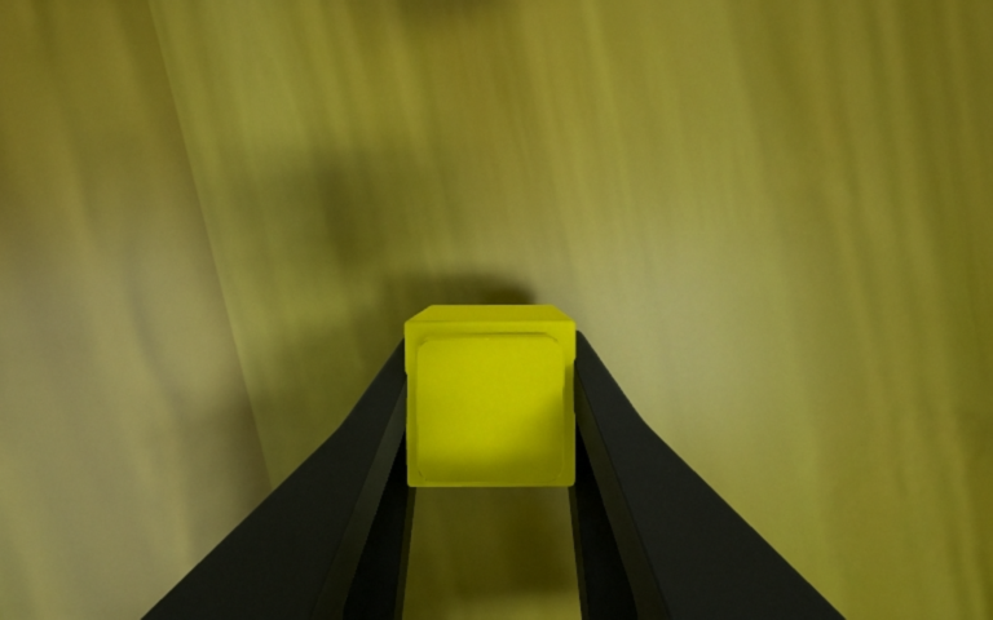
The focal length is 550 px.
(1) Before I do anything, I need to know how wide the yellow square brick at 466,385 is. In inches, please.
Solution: Around 1.2 in, I'd say.
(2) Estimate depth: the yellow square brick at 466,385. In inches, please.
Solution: I'd say 3.9 in.
